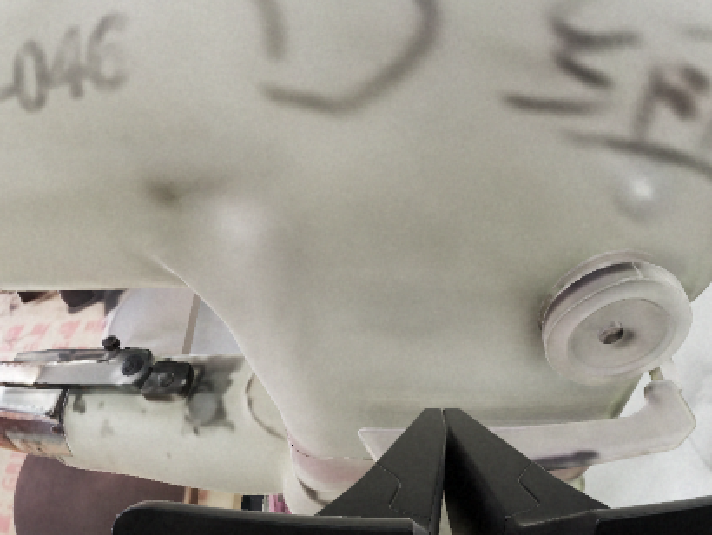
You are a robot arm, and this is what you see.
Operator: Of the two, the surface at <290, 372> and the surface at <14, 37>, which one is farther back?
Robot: surface at <290, 372>
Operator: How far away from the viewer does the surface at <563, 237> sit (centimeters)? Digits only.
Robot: 10.4
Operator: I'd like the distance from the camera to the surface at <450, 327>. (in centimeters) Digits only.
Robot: 12.6
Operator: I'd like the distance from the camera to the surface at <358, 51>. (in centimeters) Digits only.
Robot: 8.4
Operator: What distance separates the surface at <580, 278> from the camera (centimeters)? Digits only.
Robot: 10.5
